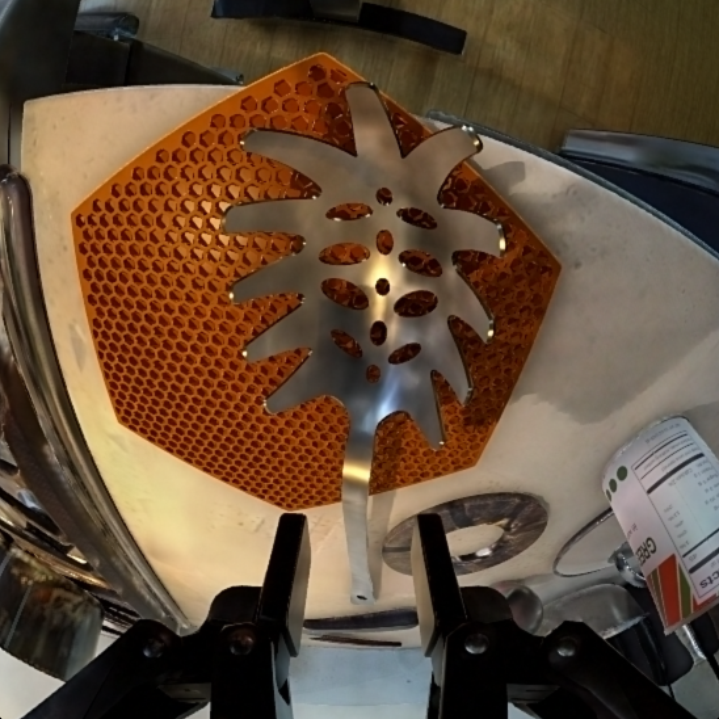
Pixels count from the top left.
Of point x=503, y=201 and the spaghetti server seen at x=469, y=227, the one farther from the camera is point x=503, y=201.
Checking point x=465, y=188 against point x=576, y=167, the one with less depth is point x=465, y=188.
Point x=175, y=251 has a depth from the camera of 101 mm.
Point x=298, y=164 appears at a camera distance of 73 mm.
